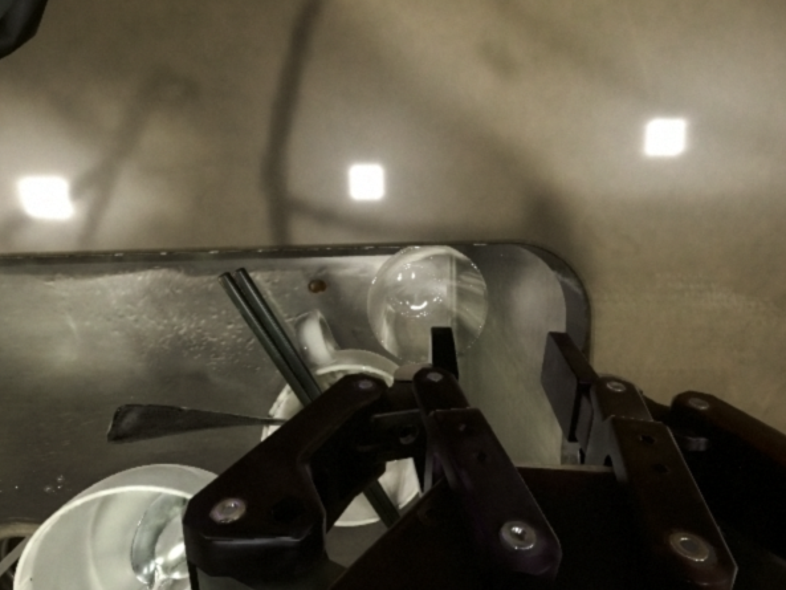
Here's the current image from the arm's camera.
**Question:** How far forward until the jaws are level with the long utensil @ column 163, row 418? Answer in a sentence.
**Answer:** I'd say 4 cm.

**Question:** Check whether the chopstick @ column 233, row 292 sits less than 20 cm away from the jaw tips.
**Answer:** yes

**Question:** Give the horizontal offset in the image from the fingertips to the long utensil @ column 163, row 418. Tell me briefly.
**Answer:** Just about 16 cm left.

**Question:** The gripper tips — how far from the dark chopsticks @ column 249, row 291? Answer in a sentence.
**Answer:** It measures 15 cm.

**Question:** What is the remaining forward travel for the fingers to reach the point at column 256, row 328? Tell me briefly.
**Answer:** The point at column 256, row 328: 8 cm.

